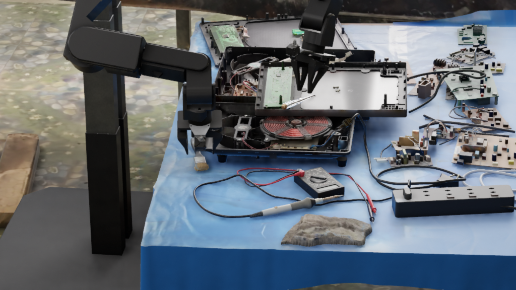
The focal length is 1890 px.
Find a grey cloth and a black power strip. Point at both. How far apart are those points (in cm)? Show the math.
Grey cloth: at (324, 229), depth ≈ 414.4 cm
Black power strip: at (408, 200), depth ≈ 423.0 cm
Offset in the image plane ≈ 20.1 cm
Depth offset = 423.0 - 414.4 = 8.6 cm
Distance = √(offset in the image plane² + depth offset²) = √(20.1² + 8.6²) = 21.9 cm
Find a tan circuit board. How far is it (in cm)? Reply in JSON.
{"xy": [493, 145], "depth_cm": 455.9}
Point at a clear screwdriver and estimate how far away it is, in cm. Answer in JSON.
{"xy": [289, 104], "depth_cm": 456.9}
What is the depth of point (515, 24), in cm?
527.3
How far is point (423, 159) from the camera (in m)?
4.498
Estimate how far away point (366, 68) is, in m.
4.811
